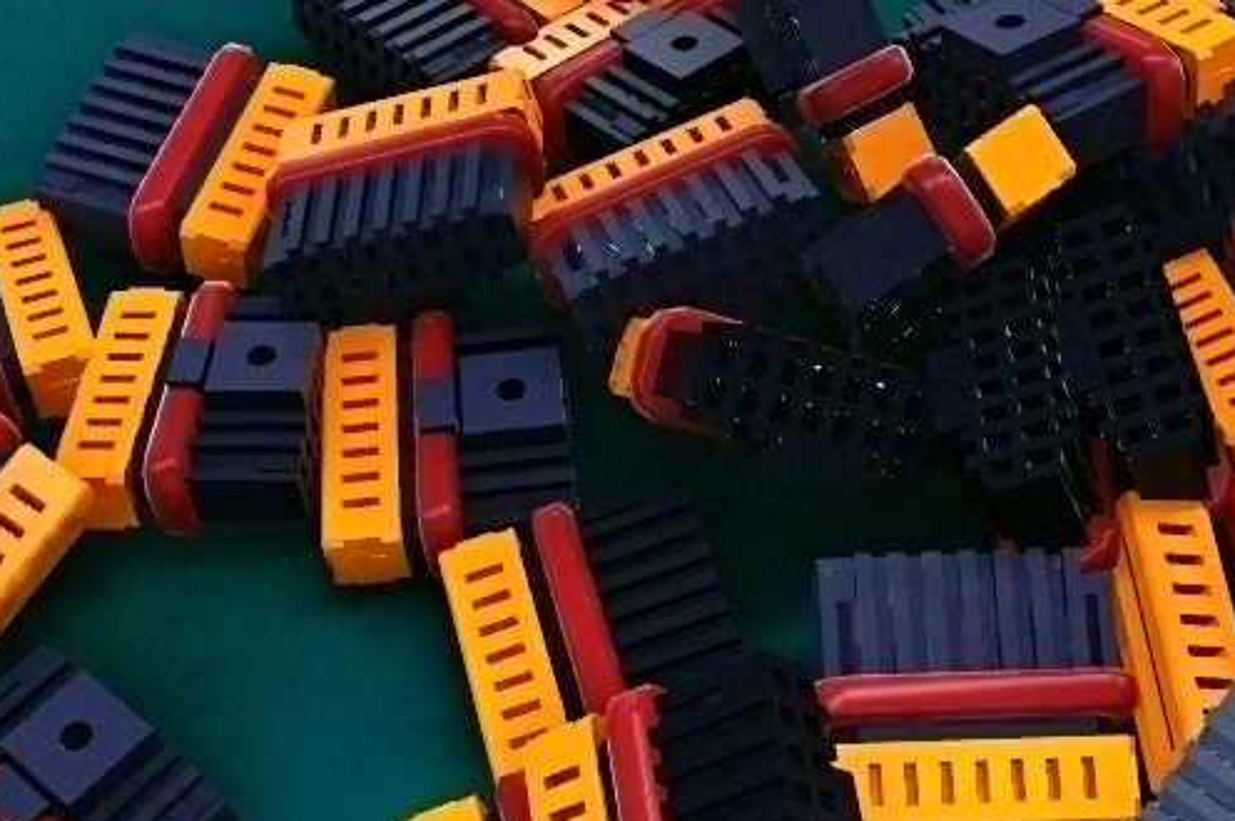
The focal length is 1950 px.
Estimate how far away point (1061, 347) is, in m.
0.21
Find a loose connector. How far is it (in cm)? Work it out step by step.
Pixel: (459, 416)
Edges: (321, 450), (572, 441)
Size in pixels = sqrt((572 - 321)**2 + (450 - 441)**2) = 251 px
Real size ~ 3.1 cm
Depth = focal length * real size / size in pixels = 1950 * 3.1 / 251 = 24.1 cm
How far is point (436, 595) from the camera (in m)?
0.24
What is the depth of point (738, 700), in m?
0.18
